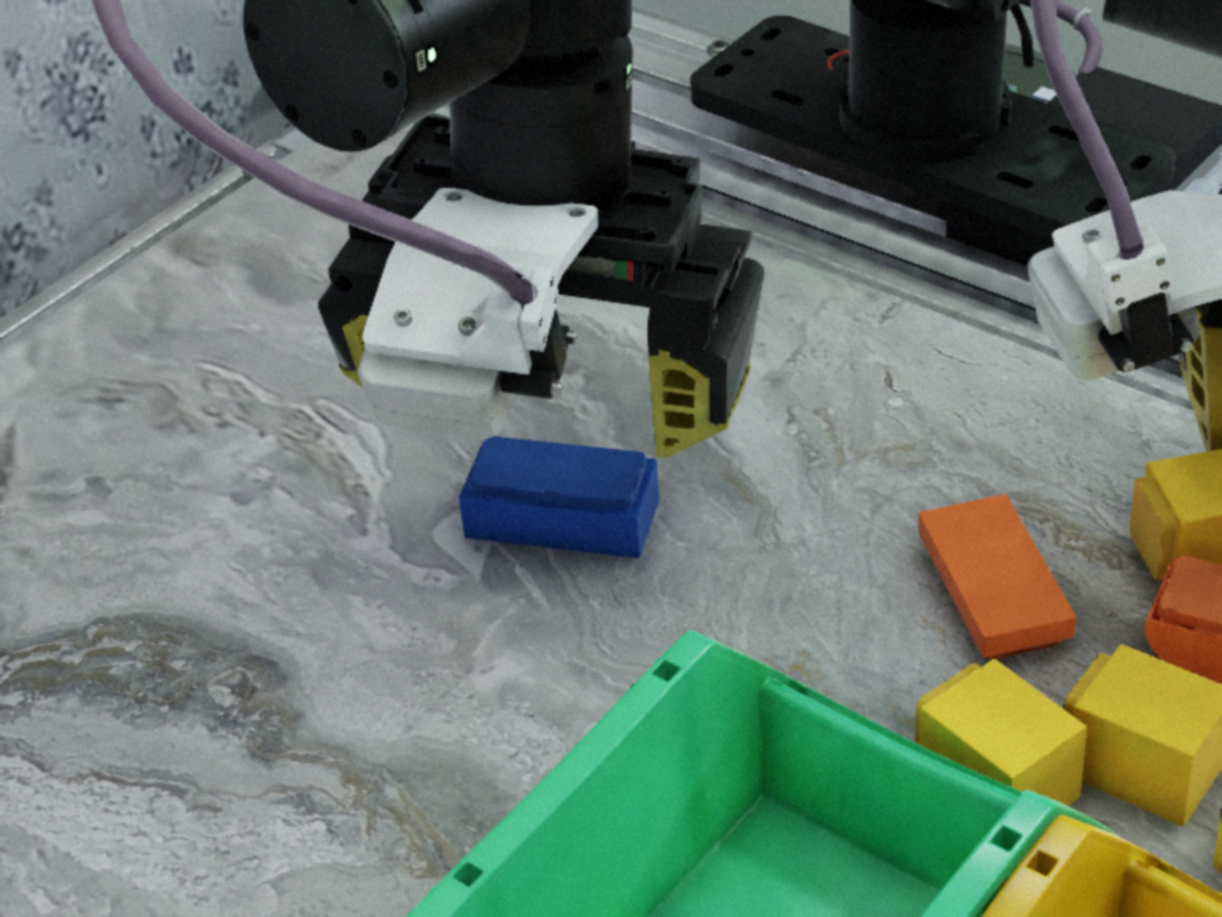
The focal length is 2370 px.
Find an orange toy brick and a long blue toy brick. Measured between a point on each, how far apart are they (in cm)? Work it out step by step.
Orange toy brick: pixel (996, 545), depth: about 79.4 cm
Long blue toy brick: pixel (576, 510), depth: about 81.4 cm
Gap in the image plane: about 14.2 cm
Depth gap = 81.4 - 79.4 = 2.0 cm
Straight-line distance = sqrt(gap in the image plane^2 + depth gap^2) = sqrt(14.2^2 + 2.0^2) = 14.3 cm
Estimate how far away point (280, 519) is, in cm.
85.1
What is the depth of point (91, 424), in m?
0.900
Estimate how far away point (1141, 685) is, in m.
0.717
